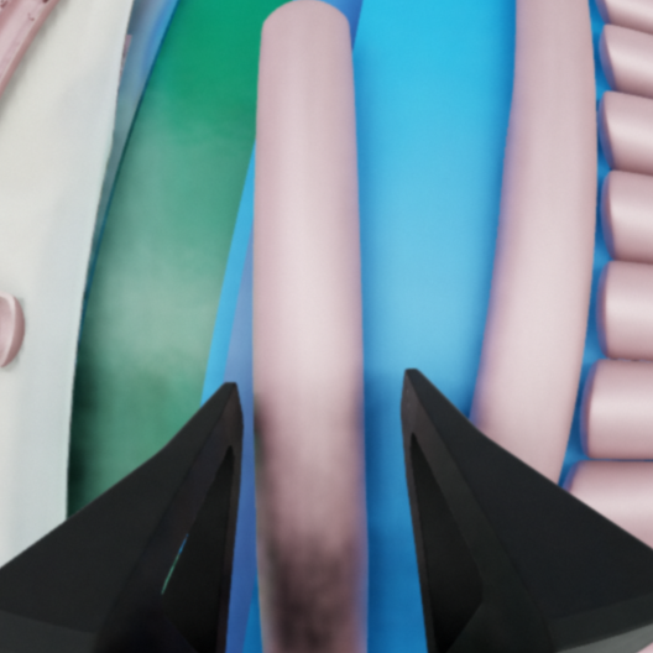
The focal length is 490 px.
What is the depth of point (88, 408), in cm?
17.4
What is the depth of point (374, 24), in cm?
14.4
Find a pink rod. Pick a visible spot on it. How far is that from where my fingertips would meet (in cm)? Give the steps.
Where the fingertips would meet: at (320, 395), depth ~ 11.4 cm
Pink rod: at (319, 408), depth ~ 10.8 cm
Ahead = object depth - fingertip depth = 10.8 - 11.4 = -0.6 cm
Right of the fingertips ~ 0.0 cm
Down from the fingertips ~ 0.2 cm
Distance = sqrt(ahead**2 + right**2 + down**2) = sqrt((-0.6)**2 + 0.0**2 + 0.2**2) = 0.6 cm
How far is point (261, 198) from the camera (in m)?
0.119
